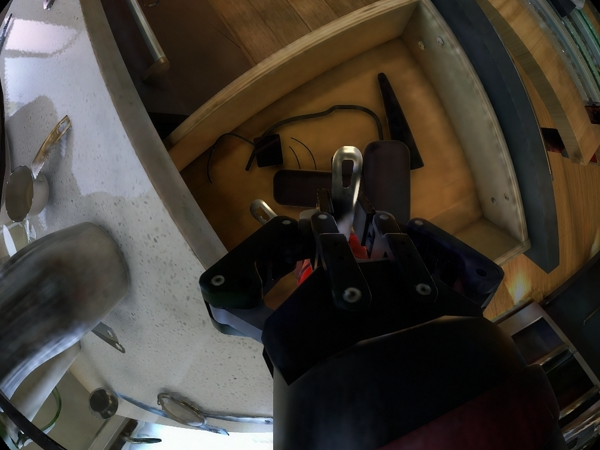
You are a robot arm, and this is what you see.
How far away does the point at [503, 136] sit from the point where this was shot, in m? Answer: 0.158
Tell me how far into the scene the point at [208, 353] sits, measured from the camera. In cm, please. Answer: 19.4
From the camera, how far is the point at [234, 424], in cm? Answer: 24.1
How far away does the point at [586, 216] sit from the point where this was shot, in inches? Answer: 32.0
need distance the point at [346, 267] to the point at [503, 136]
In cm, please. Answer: 19.5
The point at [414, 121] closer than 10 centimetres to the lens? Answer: No
